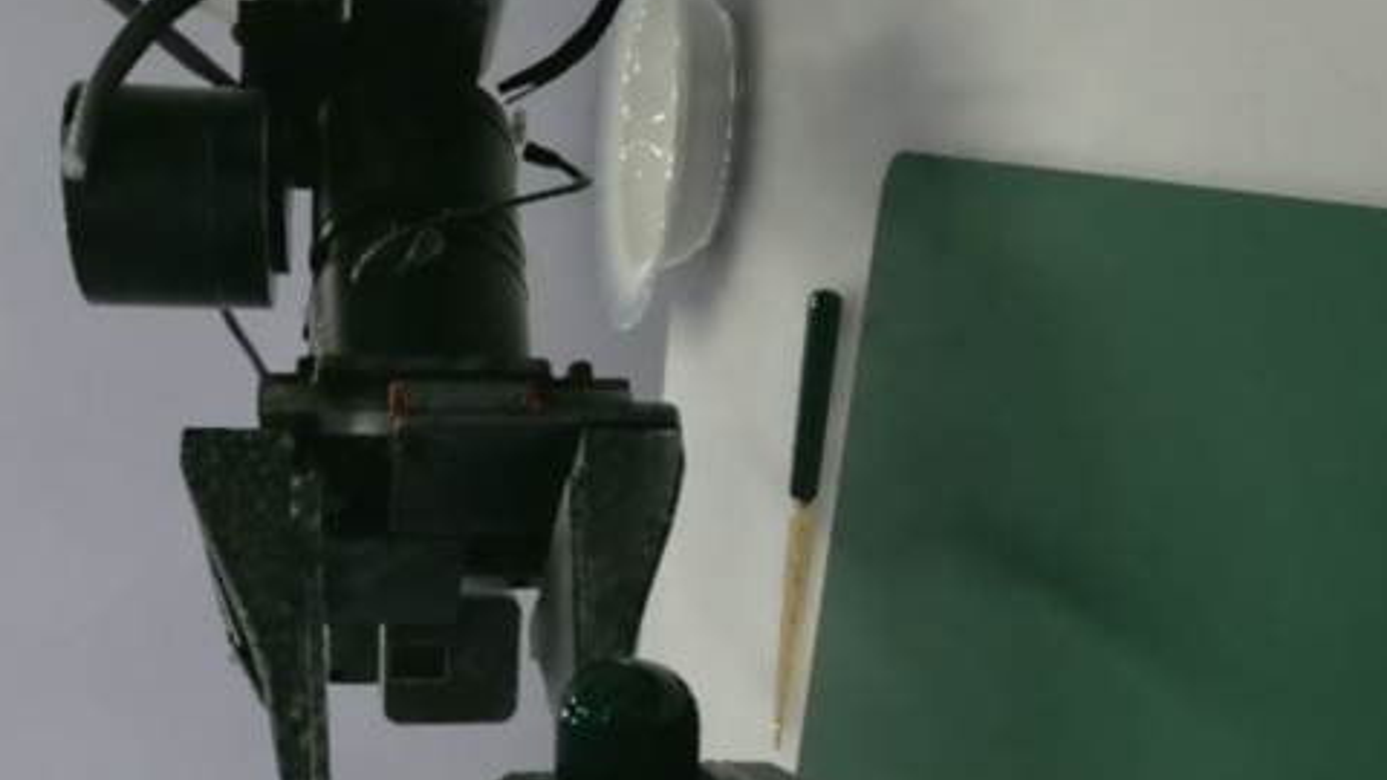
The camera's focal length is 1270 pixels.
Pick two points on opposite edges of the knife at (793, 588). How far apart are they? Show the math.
Physical span ~ 19.8 cm
Edges: (775, 750), (827, 289)
Span in pixels = sqrt((827 - 775)**2 + (750 - 289)**2) = 464 px
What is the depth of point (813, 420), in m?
0.494
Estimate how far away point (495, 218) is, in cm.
32.5
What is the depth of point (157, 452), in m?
0.817
